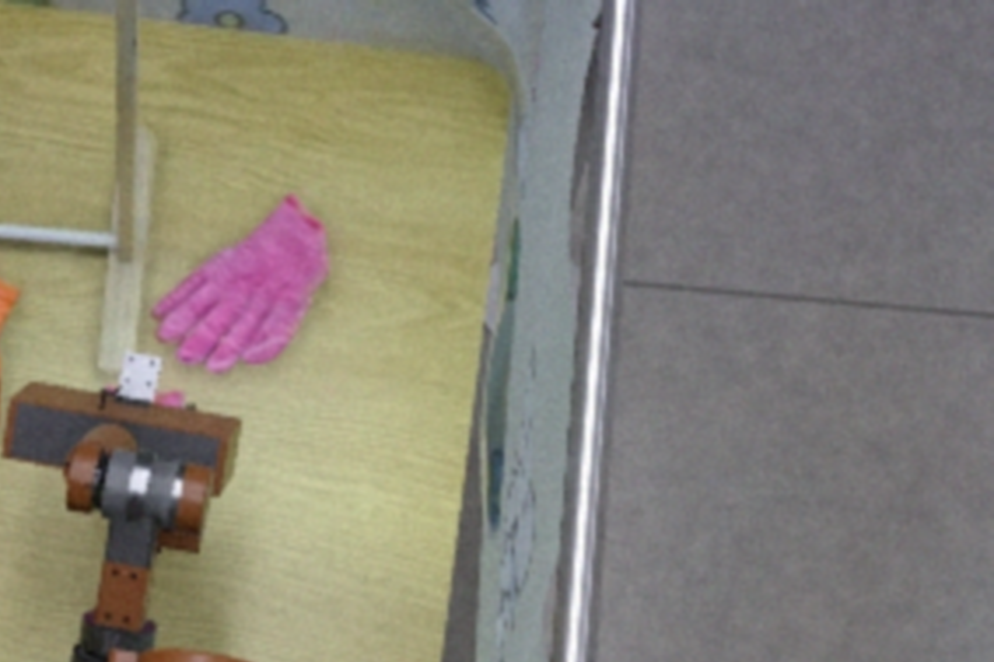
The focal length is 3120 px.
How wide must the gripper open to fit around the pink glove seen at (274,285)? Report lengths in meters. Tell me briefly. Around 0.1 meters across.
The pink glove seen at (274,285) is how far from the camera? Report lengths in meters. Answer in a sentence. Its depth is about 2.5 meters.
